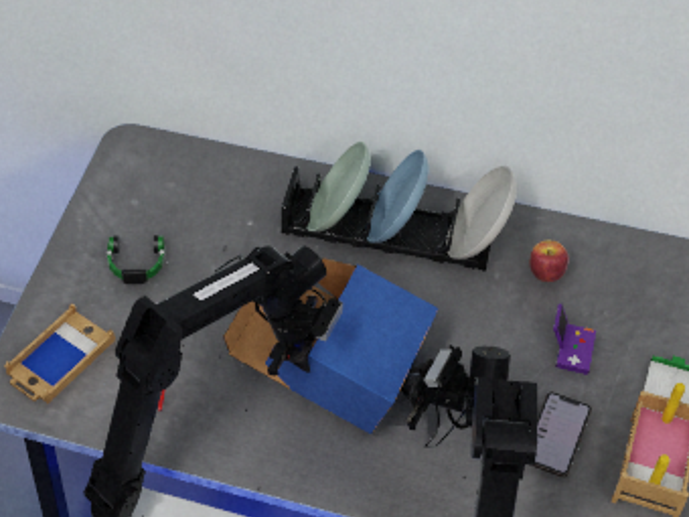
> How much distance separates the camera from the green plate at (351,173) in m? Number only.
2.66
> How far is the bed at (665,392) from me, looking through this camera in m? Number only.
2.45
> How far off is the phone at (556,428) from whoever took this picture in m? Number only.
2.40
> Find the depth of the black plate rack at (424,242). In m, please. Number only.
2.66
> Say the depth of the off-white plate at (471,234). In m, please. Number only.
2.64
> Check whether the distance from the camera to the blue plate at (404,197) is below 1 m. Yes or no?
No
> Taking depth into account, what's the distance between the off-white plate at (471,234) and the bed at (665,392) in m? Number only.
0.46
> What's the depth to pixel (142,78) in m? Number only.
2.74
